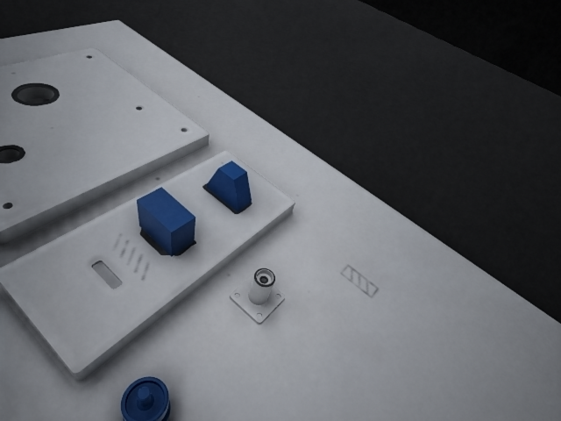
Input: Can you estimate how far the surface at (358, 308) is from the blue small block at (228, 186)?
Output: 80 mm
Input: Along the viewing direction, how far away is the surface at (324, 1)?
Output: 456 mm
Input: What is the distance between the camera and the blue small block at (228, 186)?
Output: 163 mm
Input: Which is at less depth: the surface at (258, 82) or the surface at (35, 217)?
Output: the surface at (35, 217)
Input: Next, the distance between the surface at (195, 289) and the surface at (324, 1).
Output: 442 mm
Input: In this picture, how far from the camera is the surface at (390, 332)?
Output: 154 mm
